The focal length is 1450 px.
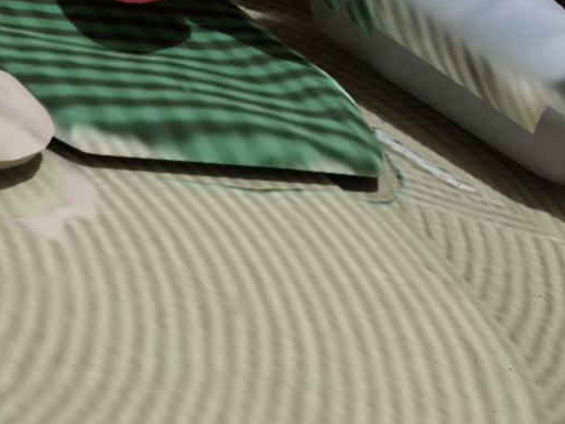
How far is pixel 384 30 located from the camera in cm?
45.7

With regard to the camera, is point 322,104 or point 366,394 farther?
point 322,104

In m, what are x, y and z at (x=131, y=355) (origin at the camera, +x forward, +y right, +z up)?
(0.304, -0.032, -0.030)

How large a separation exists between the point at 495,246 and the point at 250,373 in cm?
11.3

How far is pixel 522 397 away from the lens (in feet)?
1.089

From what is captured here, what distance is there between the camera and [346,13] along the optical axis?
0.470 meters

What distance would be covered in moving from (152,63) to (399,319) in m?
0.122

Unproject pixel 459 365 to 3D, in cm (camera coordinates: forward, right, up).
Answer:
(33.5, 4.1, -3.5)

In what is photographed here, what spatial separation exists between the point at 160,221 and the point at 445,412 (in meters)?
0.089

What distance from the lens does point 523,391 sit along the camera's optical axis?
0.334 m

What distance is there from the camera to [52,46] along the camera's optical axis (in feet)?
1.361

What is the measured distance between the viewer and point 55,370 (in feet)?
0.959

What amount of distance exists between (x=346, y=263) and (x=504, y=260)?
0.172 ft

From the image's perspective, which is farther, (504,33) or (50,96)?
(504,33)

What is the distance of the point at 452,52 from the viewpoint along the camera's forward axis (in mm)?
440

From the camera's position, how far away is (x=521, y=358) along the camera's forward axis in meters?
0.347

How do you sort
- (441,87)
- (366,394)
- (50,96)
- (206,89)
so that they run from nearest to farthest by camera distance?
(366,394)
(50,96)
(206,89)
(441,87)
